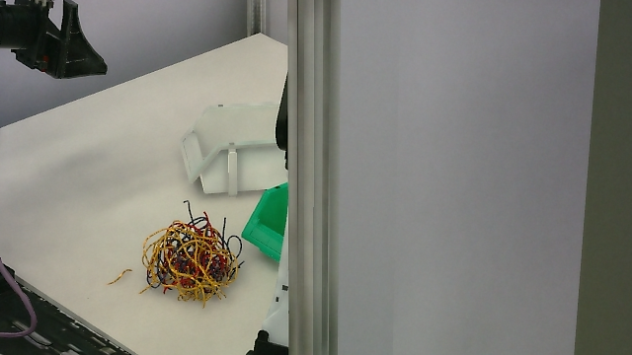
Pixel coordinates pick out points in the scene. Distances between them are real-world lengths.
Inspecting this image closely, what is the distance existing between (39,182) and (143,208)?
15.8cm

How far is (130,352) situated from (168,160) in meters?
0.477

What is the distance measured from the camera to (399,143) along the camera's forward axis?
74.26 inches

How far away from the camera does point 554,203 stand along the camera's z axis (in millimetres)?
2076

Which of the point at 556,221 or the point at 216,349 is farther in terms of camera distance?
the point at 216,349

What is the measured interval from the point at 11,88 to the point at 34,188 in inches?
9.63

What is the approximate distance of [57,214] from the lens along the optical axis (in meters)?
2.988

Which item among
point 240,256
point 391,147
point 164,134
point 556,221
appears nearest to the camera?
point 391,147

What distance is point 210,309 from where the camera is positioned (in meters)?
2.785

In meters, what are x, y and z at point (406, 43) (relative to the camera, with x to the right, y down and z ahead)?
(0.073, -0.108, 1.847)

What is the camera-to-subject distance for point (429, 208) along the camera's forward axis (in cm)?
194.6

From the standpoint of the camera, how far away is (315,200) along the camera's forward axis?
1.813m

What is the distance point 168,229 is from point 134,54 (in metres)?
0.640

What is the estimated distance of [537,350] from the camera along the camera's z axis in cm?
214.3

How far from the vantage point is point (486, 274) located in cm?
204.0

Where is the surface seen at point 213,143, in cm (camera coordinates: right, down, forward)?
(-13.9, -4.6, 311.4)

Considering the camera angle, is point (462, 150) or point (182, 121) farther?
point (182, 121)
